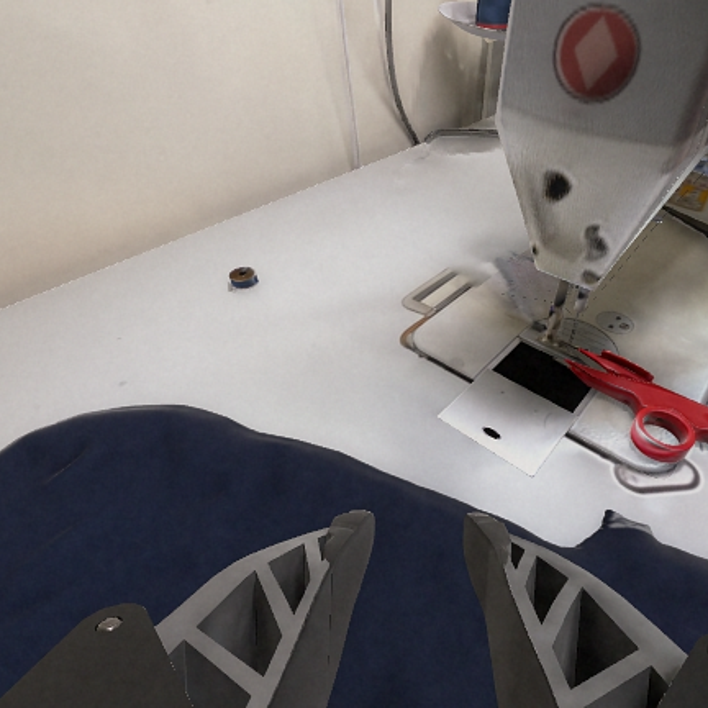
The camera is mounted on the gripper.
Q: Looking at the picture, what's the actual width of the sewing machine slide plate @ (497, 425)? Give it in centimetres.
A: 6 centimetres
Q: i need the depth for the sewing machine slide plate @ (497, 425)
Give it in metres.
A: 0.26 metres
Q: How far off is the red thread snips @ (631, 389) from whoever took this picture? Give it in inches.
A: 11 inches
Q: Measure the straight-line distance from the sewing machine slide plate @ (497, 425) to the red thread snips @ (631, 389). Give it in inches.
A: 3 inches
